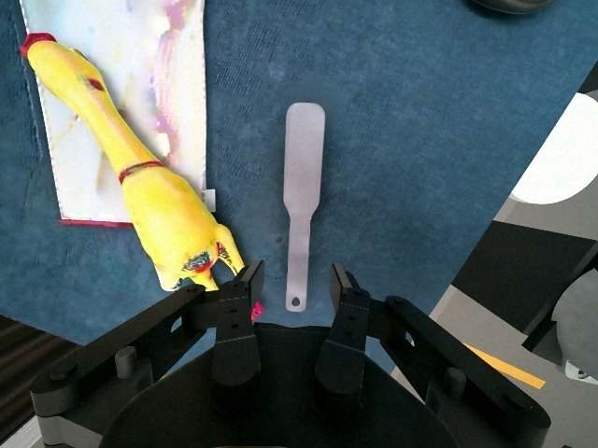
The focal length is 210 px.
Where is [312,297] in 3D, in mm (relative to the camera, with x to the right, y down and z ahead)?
(17, 93, 261)

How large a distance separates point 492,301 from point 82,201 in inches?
22.68

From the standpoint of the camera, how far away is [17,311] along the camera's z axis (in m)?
0.274

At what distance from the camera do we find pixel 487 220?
0.780 feet

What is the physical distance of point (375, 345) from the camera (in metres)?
0.273

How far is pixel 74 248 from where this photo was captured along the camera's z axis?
25.6 centimetres

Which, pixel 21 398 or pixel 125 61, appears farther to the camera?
pixel 21 398

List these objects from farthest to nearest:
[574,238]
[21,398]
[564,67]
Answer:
[21,398], [574,238], [564,67]

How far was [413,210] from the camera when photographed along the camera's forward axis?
237 millimetres

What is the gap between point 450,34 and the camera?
203 millimetres

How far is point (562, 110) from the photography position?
0.214 metres

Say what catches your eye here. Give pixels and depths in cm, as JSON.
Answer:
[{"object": "light grey brush", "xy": [305, 170], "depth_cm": 20.2}, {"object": "yellow rubber chicken", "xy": [153, 205], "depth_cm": 18.3}]

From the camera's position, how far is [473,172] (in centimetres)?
22.8

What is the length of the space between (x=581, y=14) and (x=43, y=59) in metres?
0.494

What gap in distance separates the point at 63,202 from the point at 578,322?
0.612m

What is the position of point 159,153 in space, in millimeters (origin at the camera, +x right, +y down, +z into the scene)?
(-155, -78, 228)

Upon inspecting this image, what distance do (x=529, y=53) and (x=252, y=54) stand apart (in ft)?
0.911

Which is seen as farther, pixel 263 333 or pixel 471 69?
pixel 471 69
